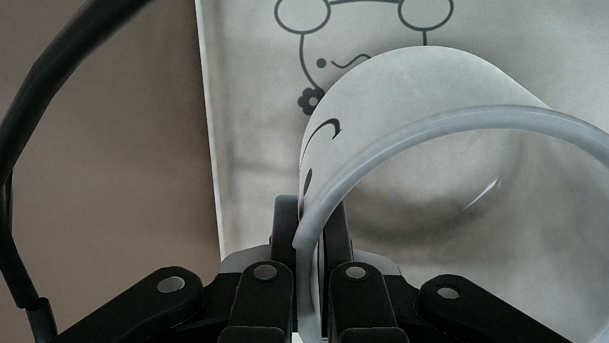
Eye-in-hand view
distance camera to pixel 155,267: 9 inches
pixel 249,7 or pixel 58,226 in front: pixel 249,7
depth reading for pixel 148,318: 4 inches
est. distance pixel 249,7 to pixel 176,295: 5 inches
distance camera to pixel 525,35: 8 inches
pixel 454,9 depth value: 8 inches
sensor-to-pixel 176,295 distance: 4 inches
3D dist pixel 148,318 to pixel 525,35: 7 inches
